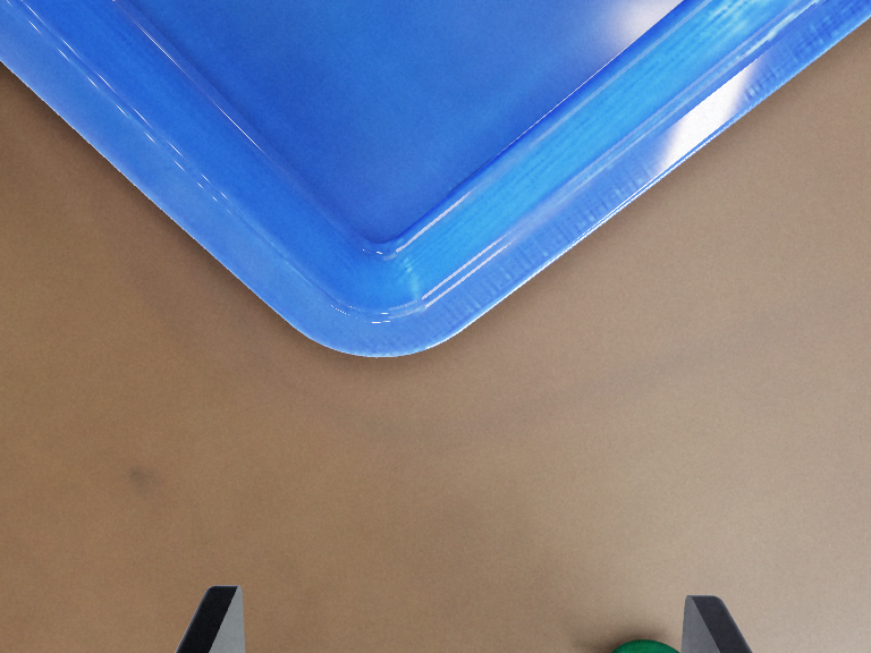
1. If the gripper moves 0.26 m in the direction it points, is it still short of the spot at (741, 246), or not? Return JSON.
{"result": false}
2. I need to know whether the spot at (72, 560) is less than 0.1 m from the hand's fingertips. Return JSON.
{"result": false}
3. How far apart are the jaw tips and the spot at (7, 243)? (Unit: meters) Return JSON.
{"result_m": 0.17}
